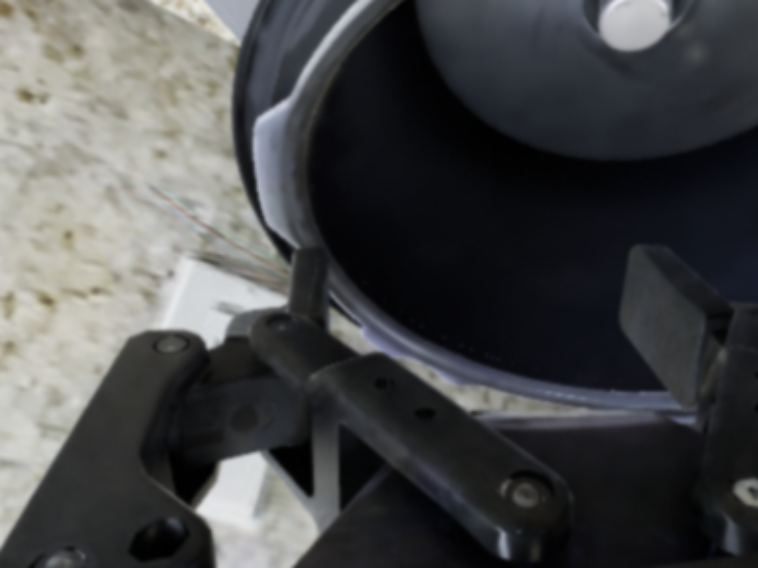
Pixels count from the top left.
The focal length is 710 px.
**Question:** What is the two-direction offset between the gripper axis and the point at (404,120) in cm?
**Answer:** 0.2 to the left, 0.6 up

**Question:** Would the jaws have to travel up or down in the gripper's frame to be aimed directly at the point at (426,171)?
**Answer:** down

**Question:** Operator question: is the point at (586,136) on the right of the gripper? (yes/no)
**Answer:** Yes

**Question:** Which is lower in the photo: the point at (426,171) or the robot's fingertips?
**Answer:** The robot's fingertips

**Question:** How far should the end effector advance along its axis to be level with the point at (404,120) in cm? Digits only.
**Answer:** 14.4

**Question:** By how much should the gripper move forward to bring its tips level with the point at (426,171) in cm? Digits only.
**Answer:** 13.8

